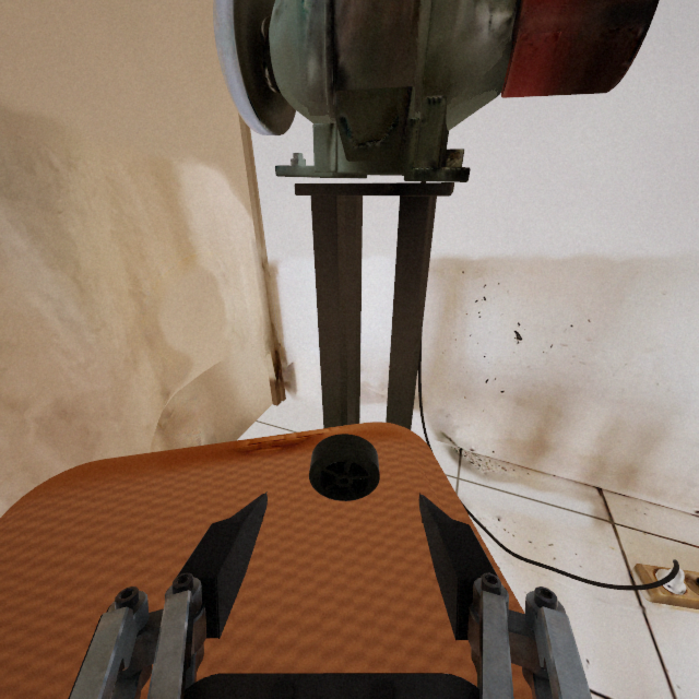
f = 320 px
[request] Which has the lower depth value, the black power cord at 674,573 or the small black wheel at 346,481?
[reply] The small black wheel is nearer the lens.
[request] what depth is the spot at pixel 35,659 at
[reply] 12.9 cm or so.
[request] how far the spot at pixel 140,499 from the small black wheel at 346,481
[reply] It's about 12.8 cm.
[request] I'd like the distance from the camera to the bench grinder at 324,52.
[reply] About 27.1 cm from the camera.
